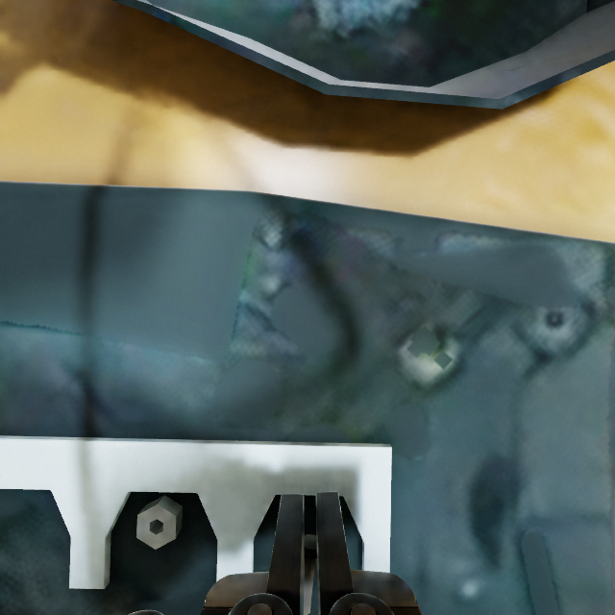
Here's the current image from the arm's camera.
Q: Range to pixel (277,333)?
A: About 12.4 cm from the camera.
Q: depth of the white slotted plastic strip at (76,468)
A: It's roughly 11.9 cm from the lens.
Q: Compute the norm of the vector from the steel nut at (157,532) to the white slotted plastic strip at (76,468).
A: Straight line: 3.5 cm.
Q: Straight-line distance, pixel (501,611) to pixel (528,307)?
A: Straight line: 10.7 cm.
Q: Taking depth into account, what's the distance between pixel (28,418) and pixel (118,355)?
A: It comes to 3.9 cm.
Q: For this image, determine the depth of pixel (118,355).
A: Looks like 12.4 cm.
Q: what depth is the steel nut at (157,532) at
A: 11.8 cm.
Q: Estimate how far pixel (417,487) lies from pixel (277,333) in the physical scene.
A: It comes to 7.3 cm.
